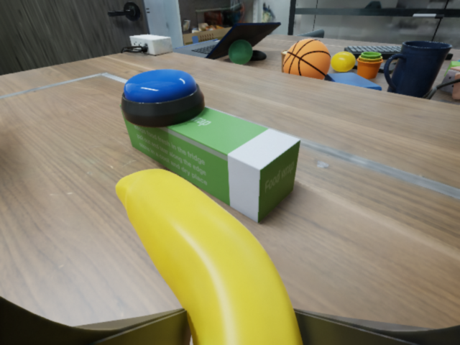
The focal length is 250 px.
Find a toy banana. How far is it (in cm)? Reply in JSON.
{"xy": [218, 277], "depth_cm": 8.0}
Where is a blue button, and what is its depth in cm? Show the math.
Pixel: (146, 100)
Endpoints: (120, 102), (203, 93)
Apparent size = sqrt((203 - 120)^2 + (102 - 93)^2) = 83 px
Physical size ≈ 8.4 cm
Distance = focal length * physical size / apparent size = 250 * 8.4 / 83 = 25.3 cm
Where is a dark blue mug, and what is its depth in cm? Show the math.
Pixel: (420, 60)
Endpoints: (393, 55), (436, 76)
Apparent size = sqrt((436 - 393)^2 + (76 - 55)^2) = 48 px
Physical size ≈ 10.2 cm
Distance = focal length * physical size / apparent size = 250 * 10.2 / 48 = 53.1 cm
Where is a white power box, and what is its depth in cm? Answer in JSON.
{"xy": [164, 45], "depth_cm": 80.6}
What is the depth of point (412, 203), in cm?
23.2
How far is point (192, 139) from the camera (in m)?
0.226
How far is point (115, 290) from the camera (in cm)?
17.5
